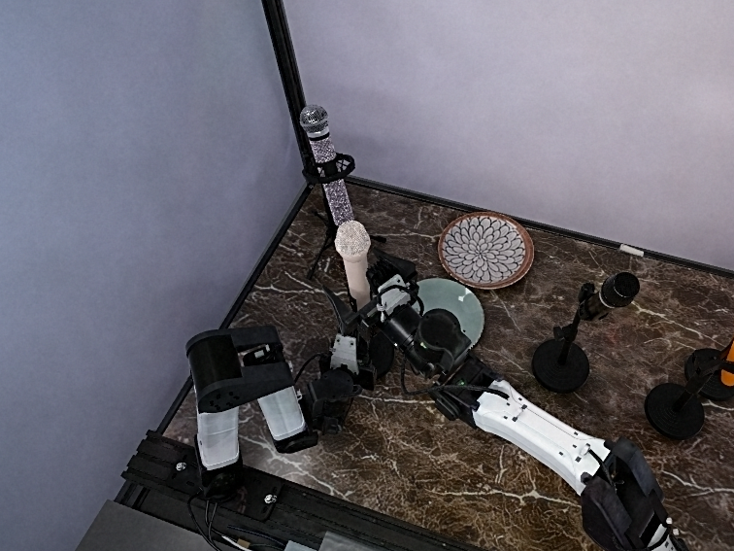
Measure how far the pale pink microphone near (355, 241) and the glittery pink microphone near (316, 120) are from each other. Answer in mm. 309
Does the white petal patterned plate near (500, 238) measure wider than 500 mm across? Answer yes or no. no
